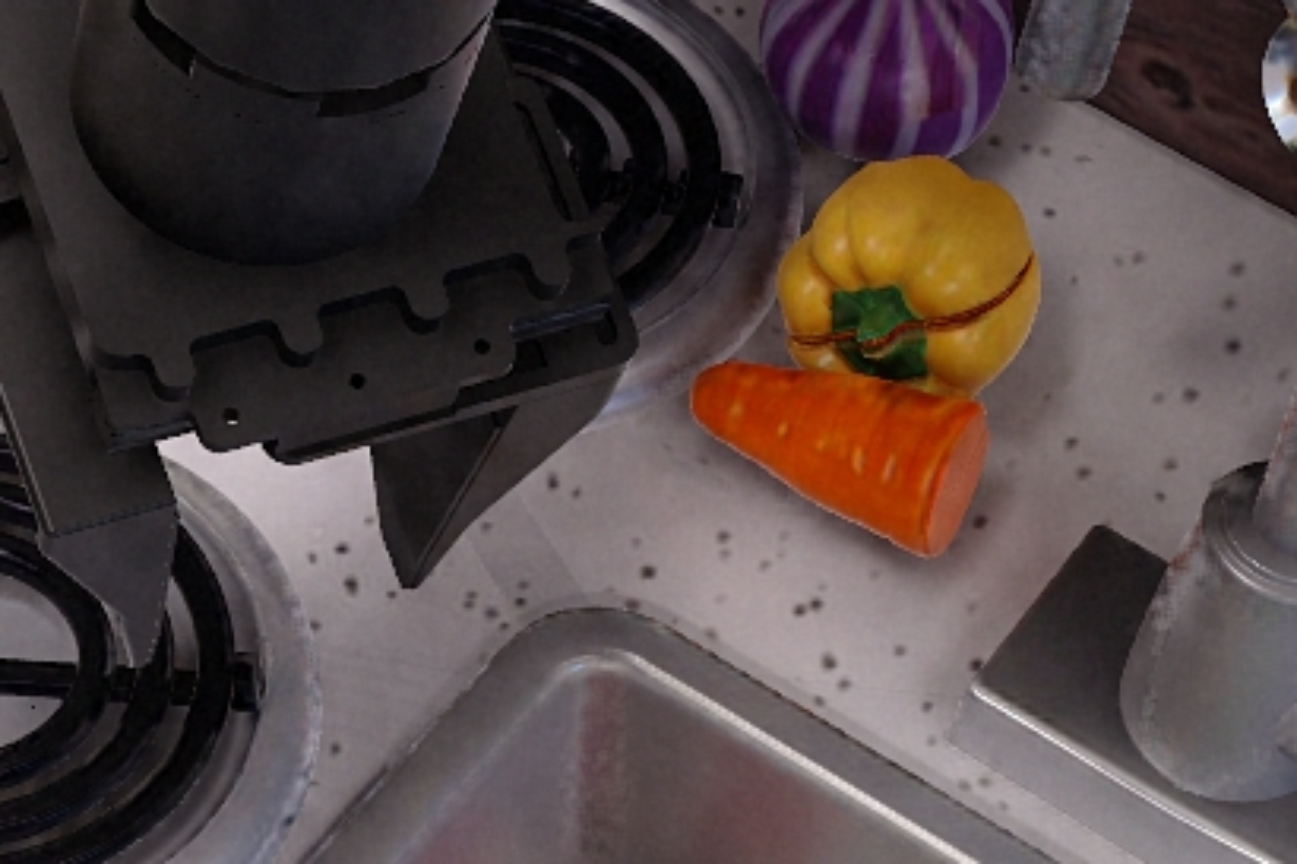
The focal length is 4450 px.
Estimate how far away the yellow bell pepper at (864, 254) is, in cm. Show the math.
Physical size ≈ 5.0 cm
Edge pixels: (775, 281), (1019, 209)
Apparent size = √((1019 − 775)² + (281 − 209)²) = 254 px
Depth = focal length × physical size / apparent size = 4450 × 5.0 / 254 = 87.6 cm
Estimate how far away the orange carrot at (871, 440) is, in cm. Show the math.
Physical size ≈ 5.7 cm
Edge pixels: (718, 363), (974, 492)
Apparent size = √((974 − 718)² + (492 − 363)²) = 287 px
Depth = focal length × physical size / apparent size = 4450 × 5.7 / 287 = 88.4 cm
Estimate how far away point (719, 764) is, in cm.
85.8
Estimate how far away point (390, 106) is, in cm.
61.3
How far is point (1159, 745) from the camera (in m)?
0.83
